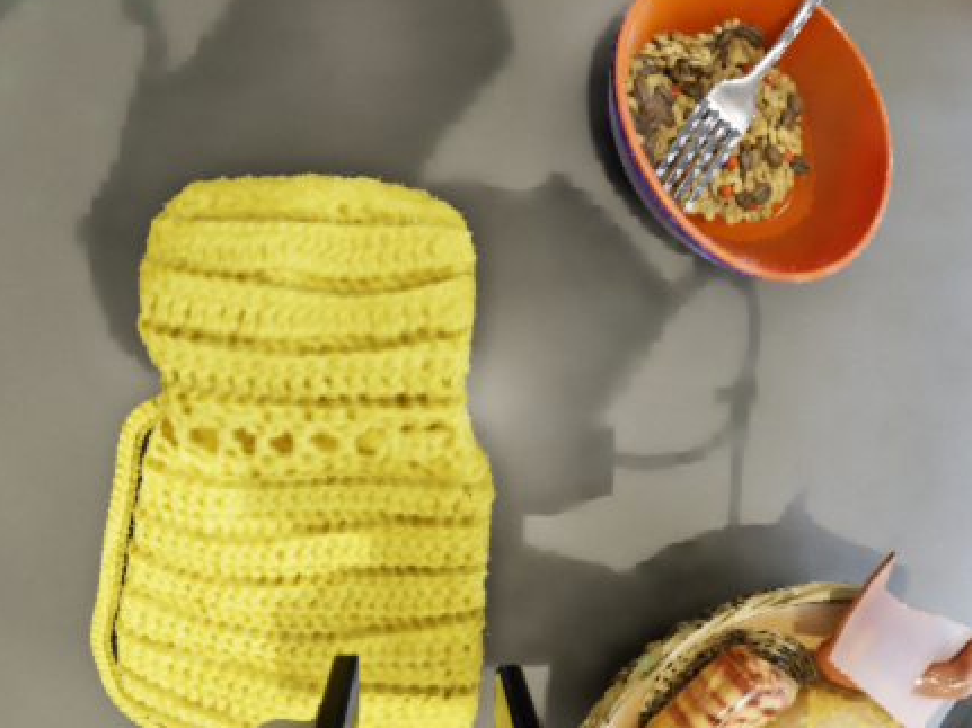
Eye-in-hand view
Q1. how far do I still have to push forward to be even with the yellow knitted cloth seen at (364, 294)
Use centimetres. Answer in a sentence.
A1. The approach-axis offset between the TCP and the yellow knitted cloth is 8.5 centimetres.

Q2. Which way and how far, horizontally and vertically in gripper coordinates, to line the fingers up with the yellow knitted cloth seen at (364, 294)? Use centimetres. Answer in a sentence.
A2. The alignment correction needed for the yellow knitted cloth seen at (364, 294) in gripper coordinates is 2.3 centimetres to the left and 10.6 centimetres up.

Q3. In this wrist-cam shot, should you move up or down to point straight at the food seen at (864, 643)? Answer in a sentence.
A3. Judging by the wrist camera, the tool tip reaches alignment with the food seen at (864, 643) by moving down.

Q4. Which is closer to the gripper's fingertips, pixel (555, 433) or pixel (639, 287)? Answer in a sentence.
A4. In the comparison of pixel (555, 433) and pixel (639, 287), the gripper's nearest is pixel (555, 433).

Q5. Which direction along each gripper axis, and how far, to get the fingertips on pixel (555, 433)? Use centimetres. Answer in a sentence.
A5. The fingertips will meet pixel (555, 433) after a gripper-frame move of 5.6 centimetres to the right, 4.8 centimetres up and 10.9 centimetres forward.

